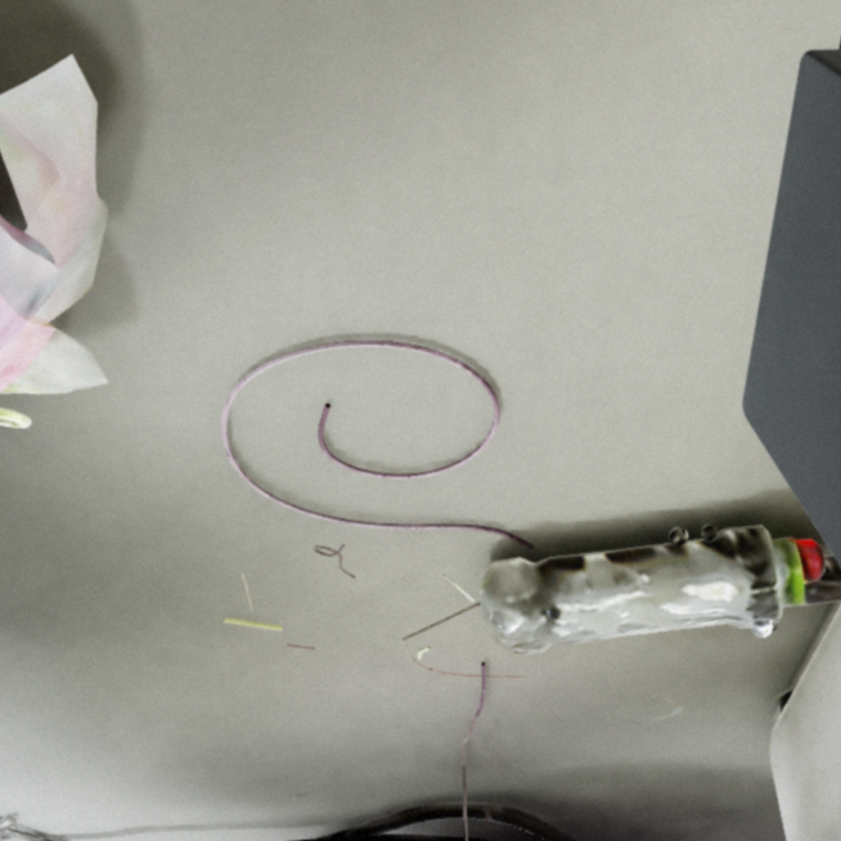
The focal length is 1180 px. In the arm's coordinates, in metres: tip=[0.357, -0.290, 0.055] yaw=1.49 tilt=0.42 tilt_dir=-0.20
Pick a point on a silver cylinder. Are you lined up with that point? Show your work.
Silver cylinder: pixel (713, 580)
Spot straight below the gripper: above the image
Offset right in the image: about 0.088 m
Offset up in the image: about -0.193 m
Image right, in the arm's axes = (cos(yaw), sin(yaw)) = (cos(1.49), sin(1.49)) = (0.081, 0.997)
Image up, in the arm's axes = (-sin(yaw), cos(yaw)) = (-0.997, 0.081)
Move = offset right * image right + offset up * image up = 0.088 * (0.081, 0.997) + (-0.193) * (-0.997, 0.081) = (0.200, 0.072) m
New position = tip + move = (0.357, -0.290) + (0.200, 0.072) = (0.557, -0.218) m
Distance to move = sqrt(0.200^2 + 0.072^2) = 0.213 m
Lined up (within 0.02 m)? 0.213 >= 0.02, so no
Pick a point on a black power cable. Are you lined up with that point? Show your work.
Black power cable: pixel (441, 810)
Spot straight below the gripper: above the image
Offset right in the image: about 0.038 m
Offset up in the image: about -0.405 m
Image right, in the arm's axes = (cos(yaw), sin(yaw)) = (cos(1.49), sin(1.49)) = (0.081, 0.997)
Image up, in the arm's axes = (-sin(yaw), cos(yaw)) = (-0.997, 0.081)
Move = offset right * image right + offset up * image up = 0.038 * (0.081, 0.997) + (-0.405) * (-0.997, 0.081) = (0.407, 0.005) m
New position = tip + move = (0.357, -0.290) + (0.407, 0.005) = (0.764, -0.285) m
Distance to move = sqrt(0.407^2 + 0.005^2) = 0.407 m
Lined up (within 0.02 m)? 0.407 >= 0.02, so no
